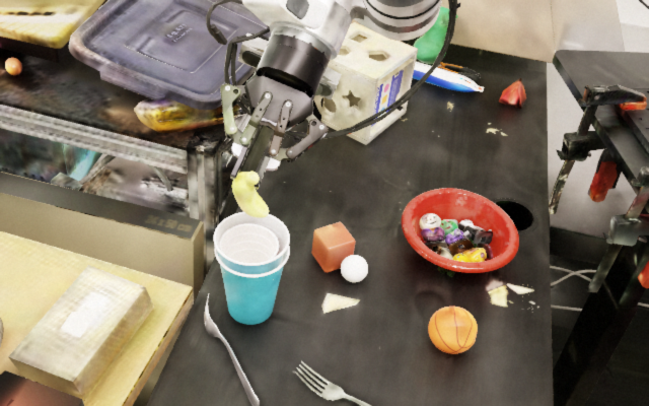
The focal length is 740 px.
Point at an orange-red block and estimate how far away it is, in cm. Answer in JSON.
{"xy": [338, 243], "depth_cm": 105.5}
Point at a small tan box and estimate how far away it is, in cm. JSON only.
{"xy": [99, 326], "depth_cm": 88.6}
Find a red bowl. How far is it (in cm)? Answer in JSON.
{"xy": [451, 205], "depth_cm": 116.6}
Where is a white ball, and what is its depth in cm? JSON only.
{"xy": [351, 264], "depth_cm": 104.6}
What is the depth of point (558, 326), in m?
2.02
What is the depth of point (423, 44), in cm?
148.9
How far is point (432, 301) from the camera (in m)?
1.05
